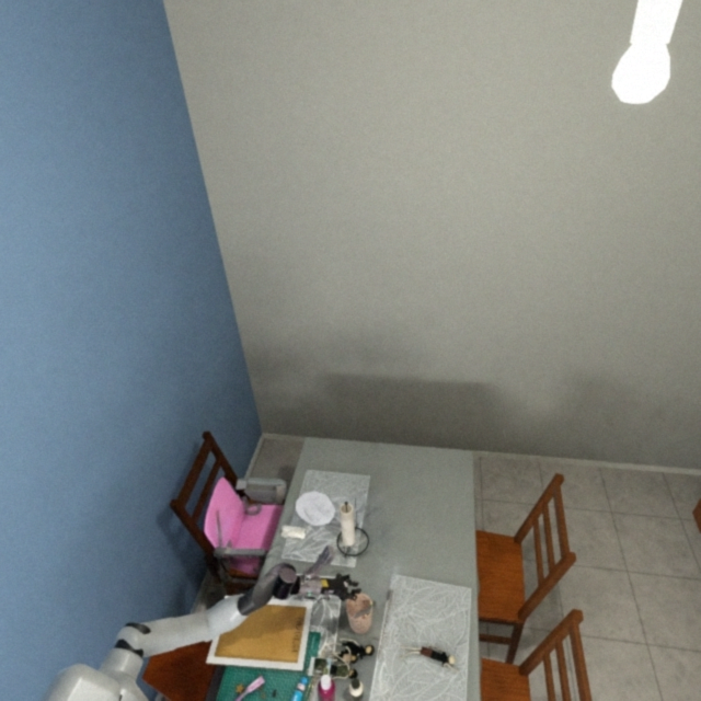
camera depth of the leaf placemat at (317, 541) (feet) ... 7.0
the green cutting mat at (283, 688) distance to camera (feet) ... 5.6
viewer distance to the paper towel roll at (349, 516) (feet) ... 6.5
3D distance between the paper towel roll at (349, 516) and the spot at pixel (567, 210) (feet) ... 5.5
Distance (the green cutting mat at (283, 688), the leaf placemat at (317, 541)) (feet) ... 1.8
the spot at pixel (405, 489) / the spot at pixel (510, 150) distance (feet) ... 5.1
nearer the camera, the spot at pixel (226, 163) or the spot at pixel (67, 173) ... spot at pixel (67, 173)
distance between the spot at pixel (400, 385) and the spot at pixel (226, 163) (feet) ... 5.2
